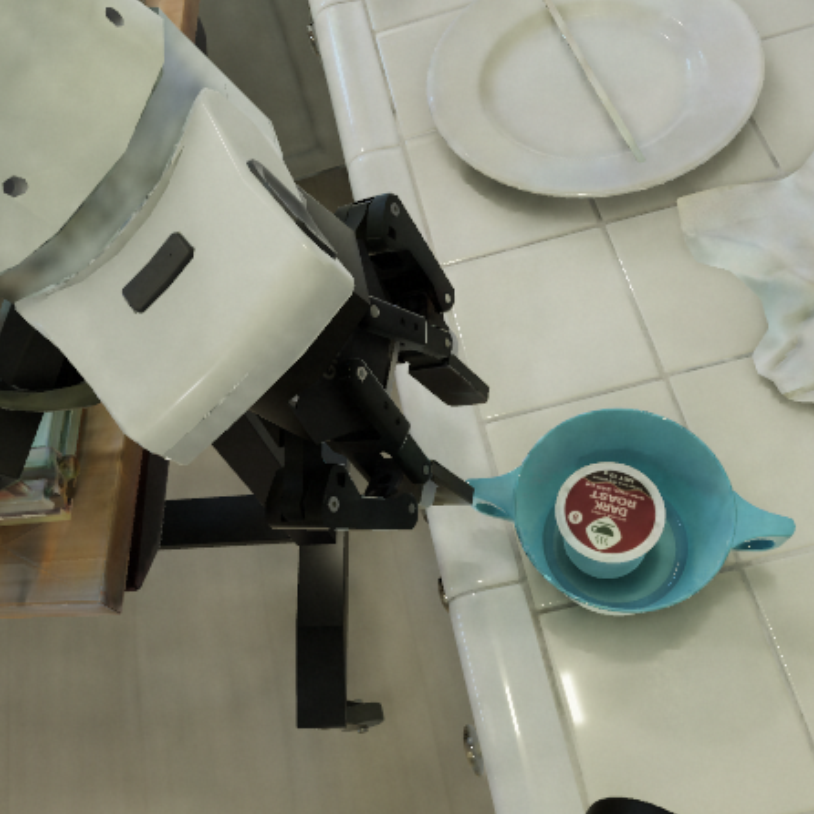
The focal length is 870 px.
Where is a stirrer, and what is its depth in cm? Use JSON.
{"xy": [563, 30], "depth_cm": 59.0}
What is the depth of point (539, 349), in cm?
50.9
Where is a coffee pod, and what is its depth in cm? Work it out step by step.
Location: (621, 513)
Endpoints: (568, 556), (647, 477)
Span in the image = √((647 - 568)² + (556 - 477)²) = 112 px
Physical span ≈ 5.5 cm
Depth = focal length · physical span / span in the image = 870 · 5.5 / 112 = 42.7 cm
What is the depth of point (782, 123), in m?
0.548
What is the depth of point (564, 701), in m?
0.422
